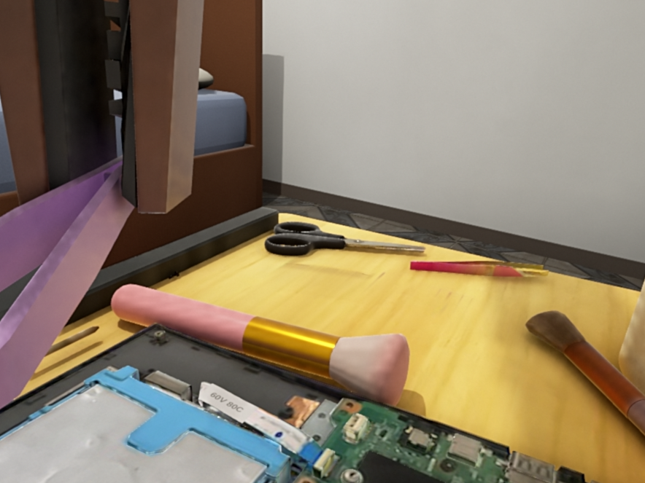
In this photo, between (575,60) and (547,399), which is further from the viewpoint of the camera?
(575,60)

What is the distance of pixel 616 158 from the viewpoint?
5.623 ft

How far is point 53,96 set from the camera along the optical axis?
74 millimetres

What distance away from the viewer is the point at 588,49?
1.661 m

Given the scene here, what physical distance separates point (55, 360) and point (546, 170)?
1.942 m

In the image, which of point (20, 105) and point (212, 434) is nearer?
point (20, 105)

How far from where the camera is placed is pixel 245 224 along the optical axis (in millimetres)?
327

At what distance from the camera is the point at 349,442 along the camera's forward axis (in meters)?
0.145

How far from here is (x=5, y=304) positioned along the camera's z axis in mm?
599

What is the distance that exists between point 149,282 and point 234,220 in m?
0.087

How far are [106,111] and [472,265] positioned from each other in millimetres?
244

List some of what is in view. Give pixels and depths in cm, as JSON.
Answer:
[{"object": "purple tweezers", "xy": [54, 234], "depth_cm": 7.1}, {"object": "large pink brush", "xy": [388, 353], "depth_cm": 16.4}, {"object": "black scissors", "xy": [303, 237], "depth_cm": 32.6}]

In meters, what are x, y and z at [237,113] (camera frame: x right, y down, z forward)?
(-0.346, -0.525, 1.968)

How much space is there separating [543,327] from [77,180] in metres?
0.208

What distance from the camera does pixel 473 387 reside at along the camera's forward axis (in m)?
0.191

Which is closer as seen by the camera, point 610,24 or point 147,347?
point 147,347

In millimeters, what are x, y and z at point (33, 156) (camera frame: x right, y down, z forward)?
(-44, -13, 74)

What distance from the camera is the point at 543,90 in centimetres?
176.6
